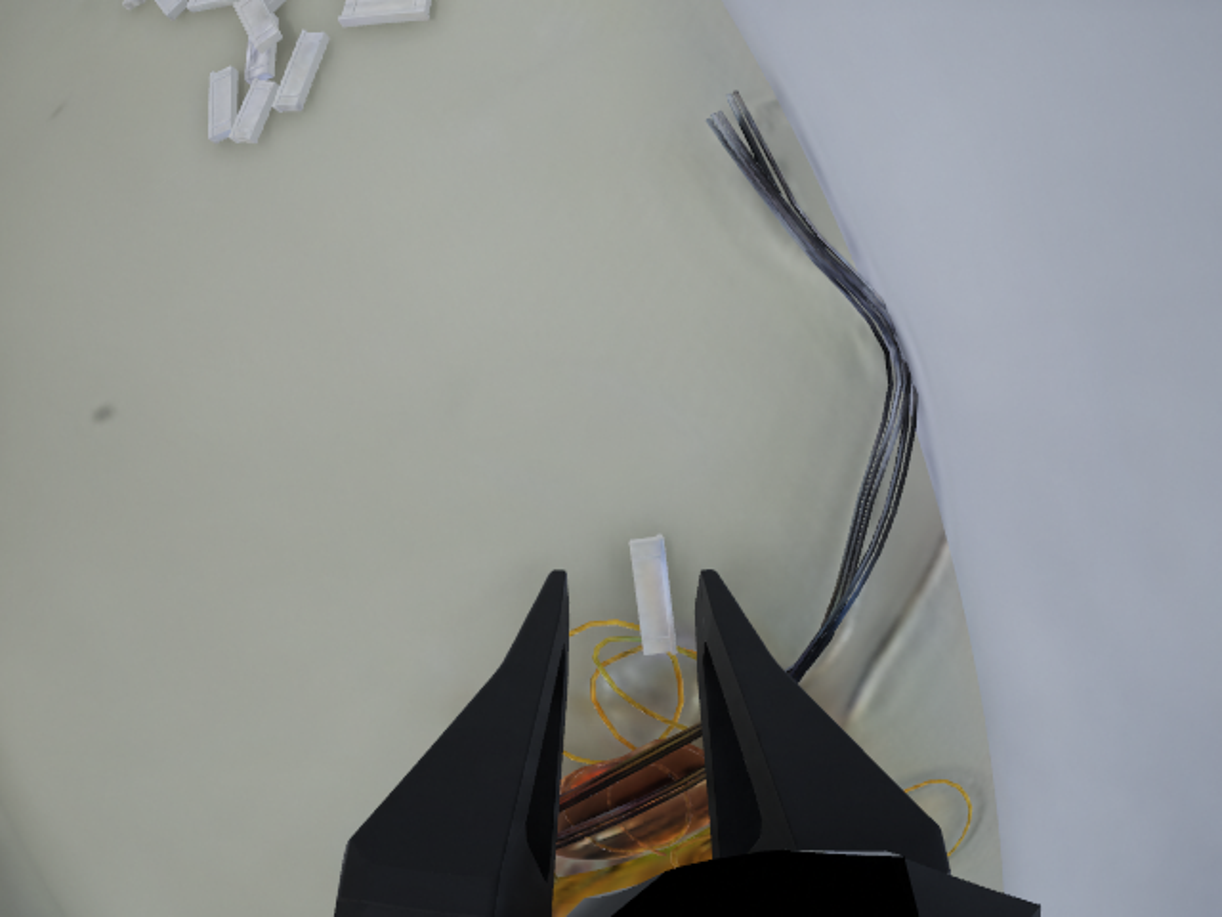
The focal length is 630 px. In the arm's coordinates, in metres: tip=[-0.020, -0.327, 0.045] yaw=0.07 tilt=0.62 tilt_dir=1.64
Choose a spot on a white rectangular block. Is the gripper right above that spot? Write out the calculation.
White rectangular block: at (650, 562)
Going straight down, the gripper lands at: (629, 563)
Error right in the picture ≈ 0.005 m
Error up in the picture ≈ 0.002 m
Picture right, in the arm's axes = (cos(yaw), sin(yaw)) = (cos(0.07), sin(0.07)) = (0.998, 0.070)
Picture up, in the arm's axes = (-sin(yaw), cos(yaw)) = (-0.070, 0.998)
Move = error right * picture right + error up * picture up = 0.005 * (0.998, 0.070) + 0.002 * (-0.070, 0.998) = (0.005, 0.002) m
New position = tip + move = (-0.020, -0.327) + (0.005, 0.002) = (-0.015, -0.325) m
Distance to move = sqrt(0.005^2 + 0.002^2) = 0.005 m
Lined up (within 0.02 m)? 0.005 < 0.02, so yes
